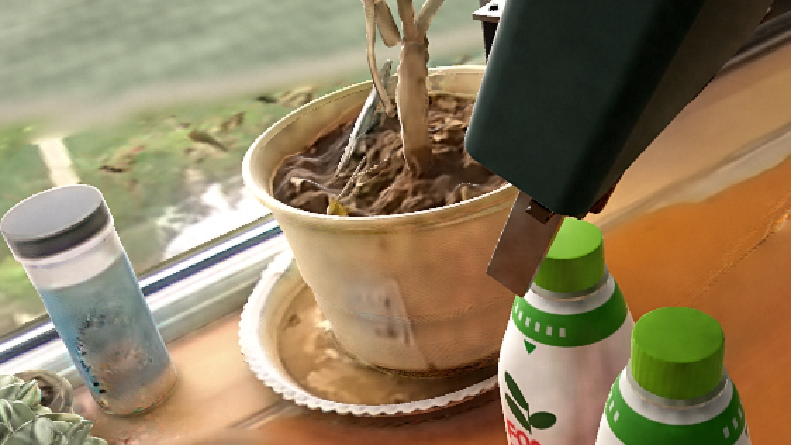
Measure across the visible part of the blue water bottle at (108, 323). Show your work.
True size ≈ 5.8 cm
Endpoints: (64, 345), (147, 305)
Size in pixels = √((147 − 64)² + (345 − 305)²) = 92 px
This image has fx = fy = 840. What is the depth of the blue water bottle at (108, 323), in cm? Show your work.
Depth = focal length × true size / size in pixels = 840 × 5.8 / 92 = 53.0 cm
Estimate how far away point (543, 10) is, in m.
0.200
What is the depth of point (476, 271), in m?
0.490
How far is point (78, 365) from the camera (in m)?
0.557
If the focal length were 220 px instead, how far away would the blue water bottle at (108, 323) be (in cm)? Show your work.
Depth = focal length × true size / size in pixels = 220 × 5.8 / 92 = 13.9 cm
